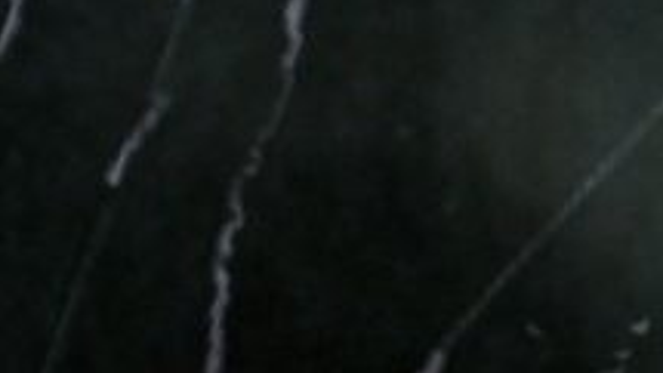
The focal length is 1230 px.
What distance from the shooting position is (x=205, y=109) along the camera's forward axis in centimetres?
10.9

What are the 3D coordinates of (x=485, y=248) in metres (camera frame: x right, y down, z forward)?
(0.014, 0.005, 0.112)

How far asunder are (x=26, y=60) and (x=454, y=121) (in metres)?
0.039

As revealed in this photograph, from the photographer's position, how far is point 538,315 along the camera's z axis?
112 millimetres

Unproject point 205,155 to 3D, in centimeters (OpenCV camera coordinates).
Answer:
(-1.1, -0.3, 10.9)

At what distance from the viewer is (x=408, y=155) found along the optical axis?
110 mm

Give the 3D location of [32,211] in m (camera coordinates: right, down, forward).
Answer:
(-0.027, 0.002, 0.108)

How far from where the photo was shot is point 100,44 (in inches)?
4.25

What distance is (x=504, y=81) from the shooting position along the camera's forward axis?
11.1 cm

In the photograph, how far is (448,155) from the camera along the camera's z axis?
0.111m

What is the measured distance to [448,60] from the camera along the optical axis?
110mm

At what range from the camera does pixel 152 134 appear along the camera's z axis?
10.9 cm

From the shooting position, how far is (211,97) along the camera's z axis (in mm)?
109
